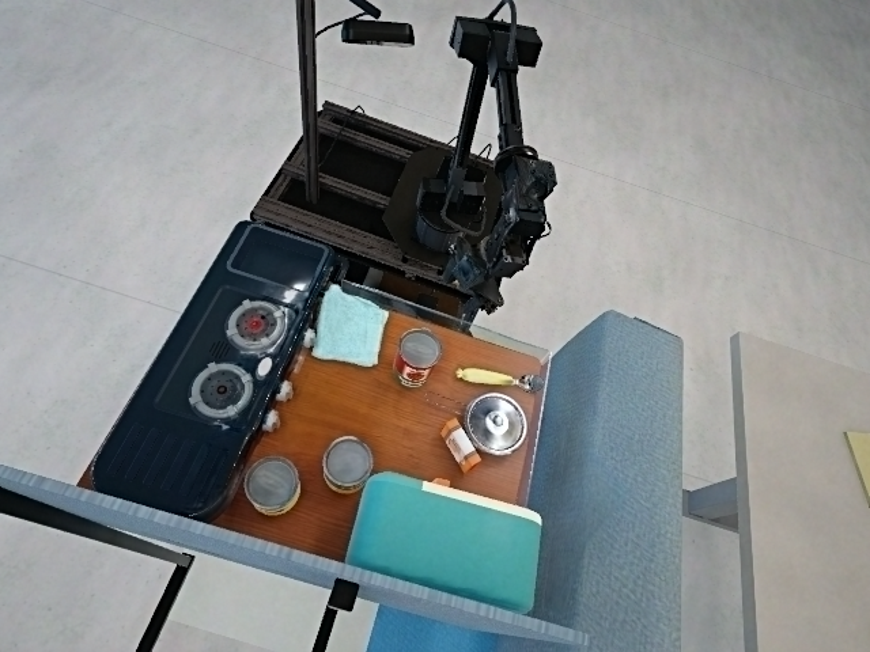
Operator: How wide does the hand have to open to take the pineapple can at pixel column 261, row 480? Give it in m. Digits only.
Robot: 0.070
Operator: What's the grasp width for the light aqua folded cloth? Give it in m. Digits only.
Robot: 0.106
Operator: What's the minimum gripper opening that fits around the tomato sauce can at pixel column 420, row 361? Give it in m. Digits only.
Robot: 0.062
Operator: How far from the camera would you say the pineapple can at pixel column 261, row 480 is? Give it in m. Digits only.
Robot: 0.671
